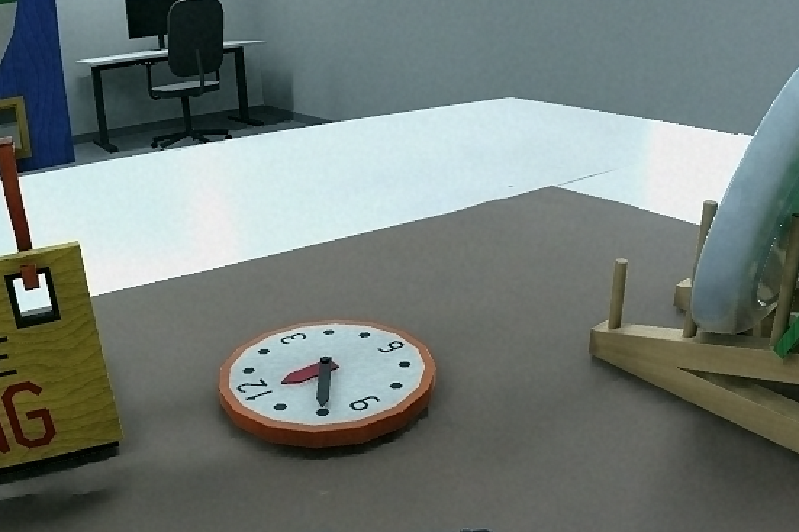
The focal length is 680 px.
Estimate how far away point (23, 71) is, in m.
0.26
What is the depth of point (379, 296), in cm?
52.5
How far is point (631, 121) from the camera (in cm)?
119.6
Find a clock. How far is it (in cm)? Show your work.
Position in the image: (280, 405)
Endpoints: (219, 384), (434, 384)
Span in pixels = 434 - 219 = 215 px
Physical span ≈ 12.5 cm
Distance = focal length * physical span / span in pixels = 680 * 12.5 / 215 = 39.5 cm
